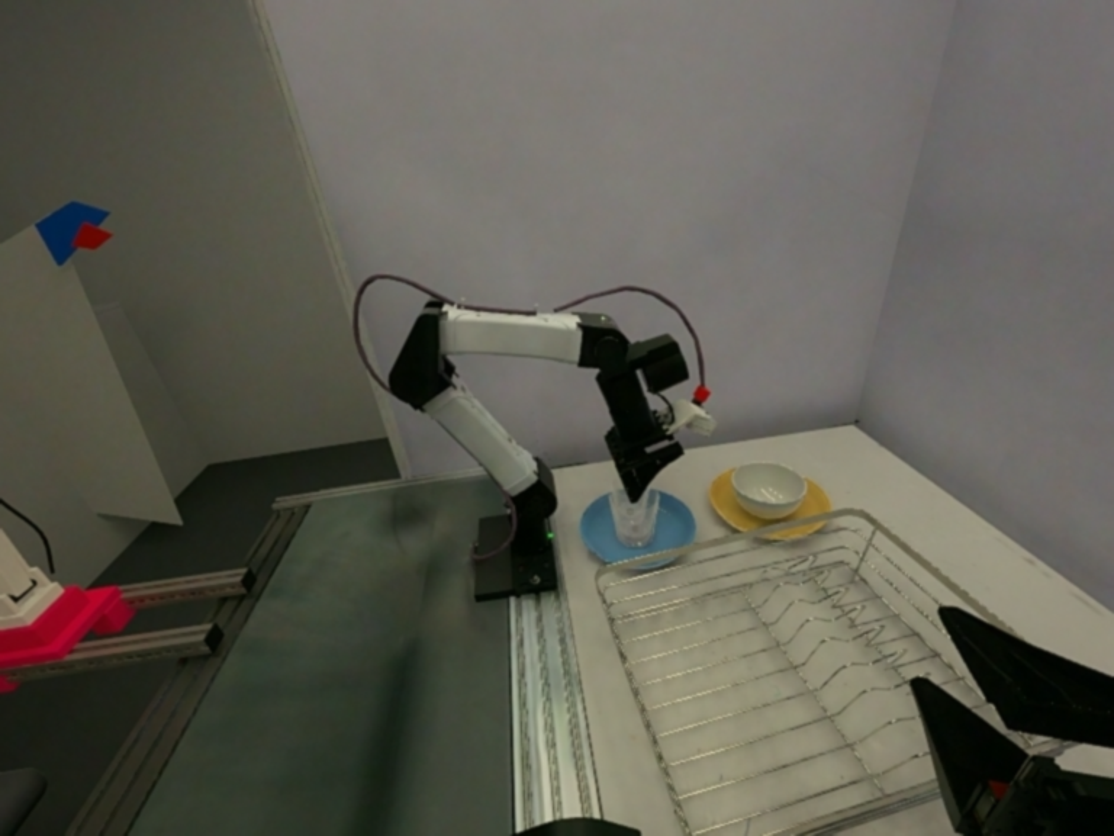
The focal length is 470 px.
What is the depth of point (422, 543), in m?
0.855
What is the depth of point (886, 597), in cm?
66.2
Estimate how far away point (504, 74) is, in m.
0.762
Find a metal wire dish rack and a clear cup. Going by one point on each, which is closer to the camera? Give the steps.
Metal wire dish rack: at (904, 801), depth ≈ 39.8 cm
Clear cup: at (633, 531), depth ≈ 77.1 cm
Comparison: 39.8 < 77.1
Closer to the camera: metal wire dish rack
